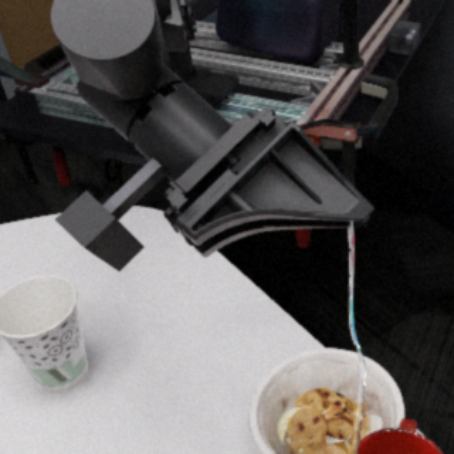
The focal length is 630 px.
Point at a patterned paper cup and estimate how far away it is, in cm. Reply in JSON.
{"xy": [44, 336], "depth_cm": 64.4}
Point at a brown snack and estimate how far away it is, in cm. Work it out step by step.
Position in the image: (294, 434)
Opposite edges: (285, 431), (327, 431)
Apparent size = 327 − 285 = 42 px
Actual size ≈ 4.4 cm
Depth = focal length × actual size / apparent size = 630 × 4.4 / 42 = 66.0 cm
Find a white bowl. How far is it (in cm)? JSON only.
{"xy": [266, 405], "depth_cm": 64.5}
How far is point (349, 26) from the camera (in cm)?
102.8
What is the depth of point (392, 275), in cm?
196.7
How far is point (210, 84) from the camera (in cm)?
98.0
